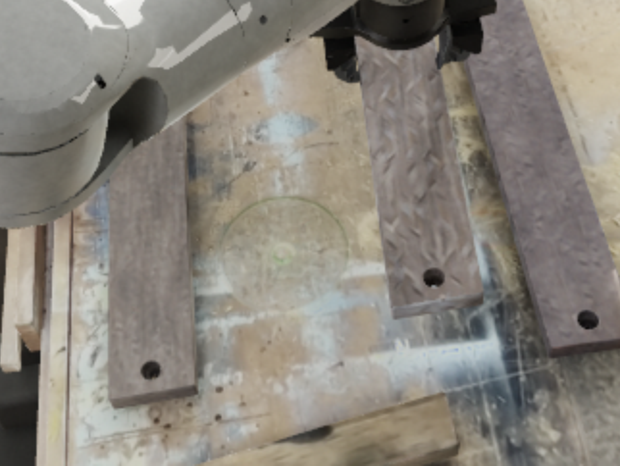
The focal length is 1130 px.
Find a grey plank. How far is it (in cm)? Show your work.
Pixel: (449, 260)
Opposite edges: (373, 178), (460, 166)
Size in pixels = √((460 − 373)² + (178 − 166)²) = 88 px
True size ≈ 7.0 cm
Distance from the camera = focal length × true size / size in pixels = 1130 × 7.0 / 88 = 89.9 cm
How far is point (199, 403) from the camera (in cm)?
92.2
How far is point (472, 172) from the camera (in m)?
1.02
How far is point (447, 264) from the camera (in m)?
0.86
